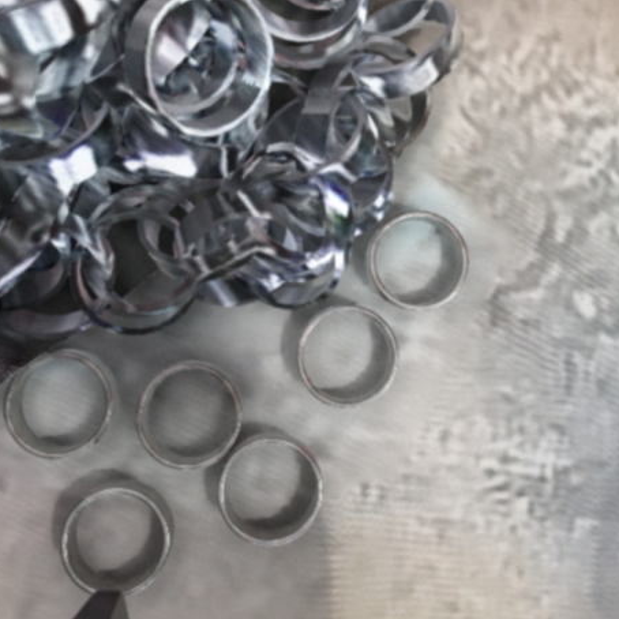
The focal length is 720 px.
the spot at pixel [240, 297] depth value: 27.1 cm
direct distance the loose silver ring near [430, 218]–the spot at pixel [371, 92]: 5.3 cm
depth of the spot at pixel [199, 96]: 24.4 cm
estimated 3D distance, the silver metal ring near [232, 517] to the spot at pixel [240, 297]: 7.9 cm
